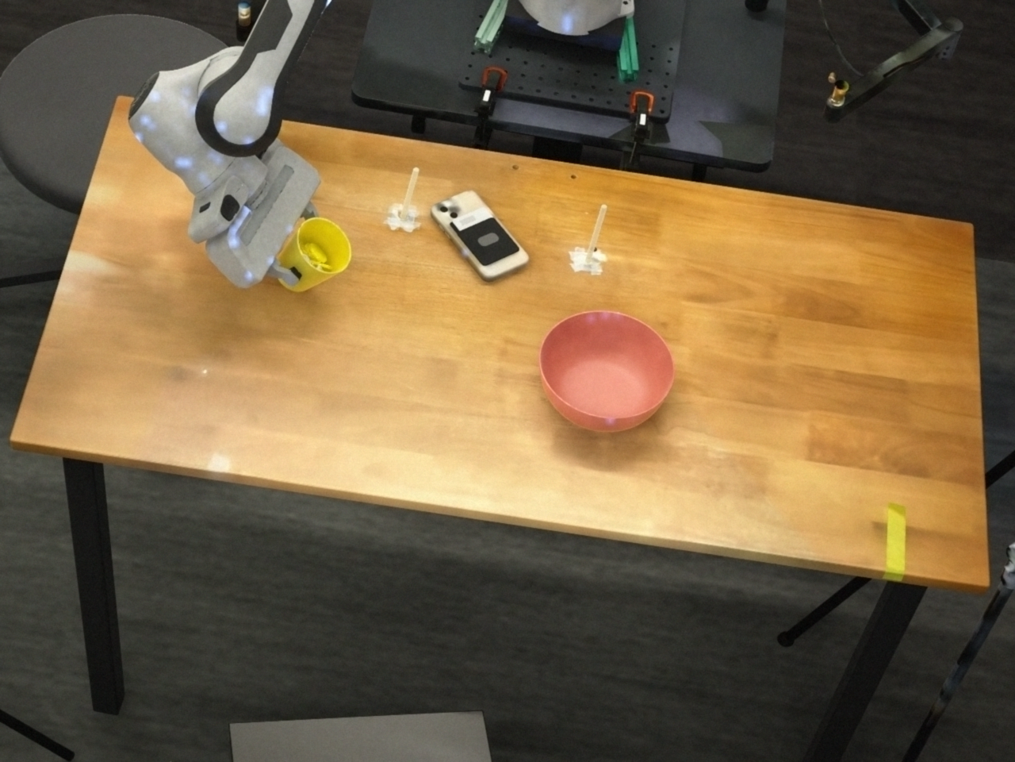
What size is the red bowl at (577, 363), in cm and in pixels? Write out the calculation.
Actual span ≈ 16.8 cm
Edges: (540, 371), (674, 371)
Span in the image = 674 - 540 = 134 px
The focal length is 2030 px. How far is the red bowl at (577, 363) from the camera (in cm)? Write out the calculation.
Distance from the camera = focal length * actual span / span in the image = 2030 * 16.8 / 134 = 254.5 cm
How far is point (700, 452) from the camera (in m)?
2.524
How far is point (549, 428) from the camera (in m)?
2.522
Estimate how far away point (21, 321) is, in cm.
348.0
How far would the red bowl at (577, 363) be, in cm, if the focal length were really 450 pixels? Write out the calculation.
Distance from the camera = focal length * actual span / span in the image = 450 * 16.8 / 134 = 56.4 cm
